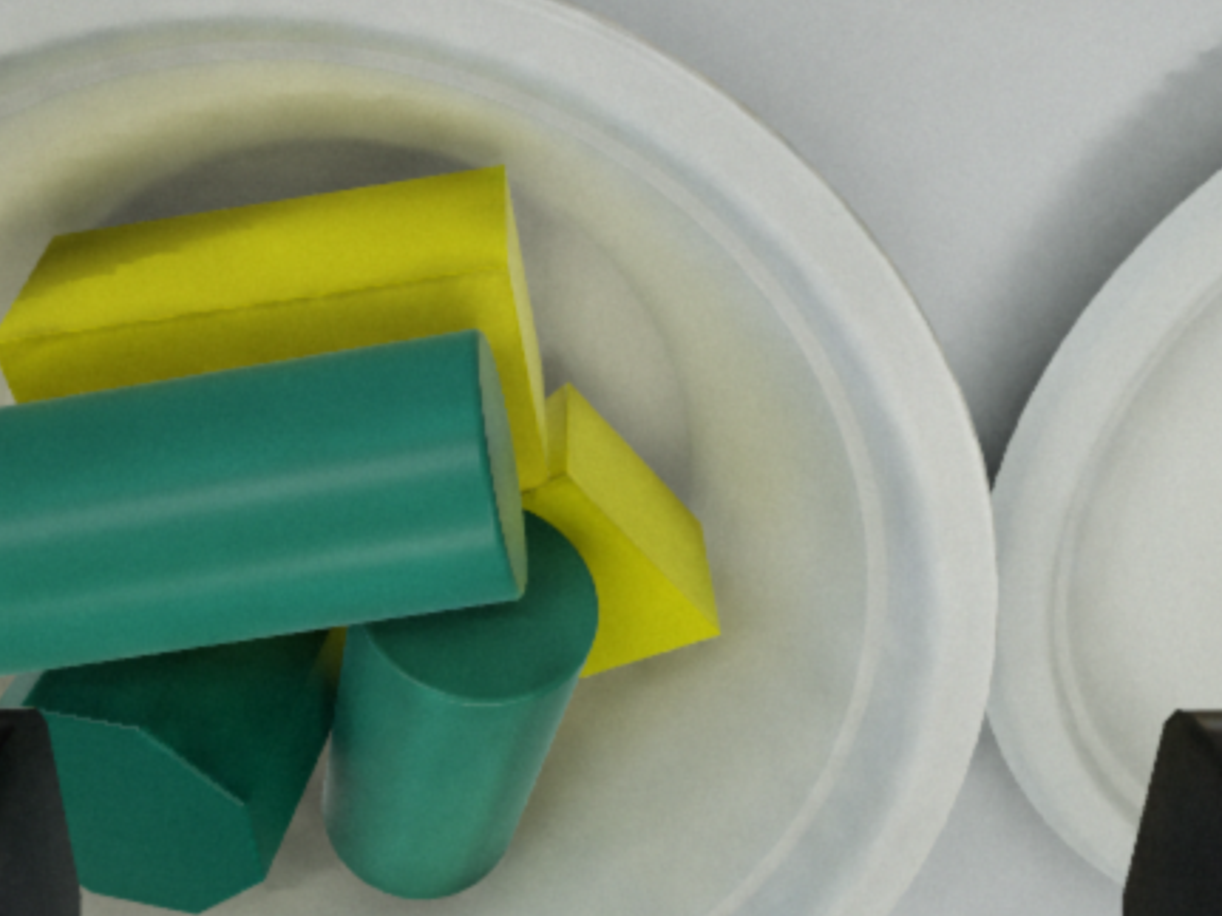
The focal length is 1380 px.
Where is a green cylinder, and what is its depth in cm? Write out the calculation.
Pixel: (279, 511)
Edge pixels: (191, 374), (231, 640)
Size in pixels = sqrt((231 - 191)^2 + (640 - 374)^2) = 269 px
Real size: about 2.8 cm
Depth = focal length * real size / size in pixels = 1380 * 2.8 / 269 = 14.4 cm
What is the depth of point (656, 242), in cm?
16.9
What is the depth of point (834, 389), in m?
0.15
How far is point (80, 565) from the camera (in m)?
0.14
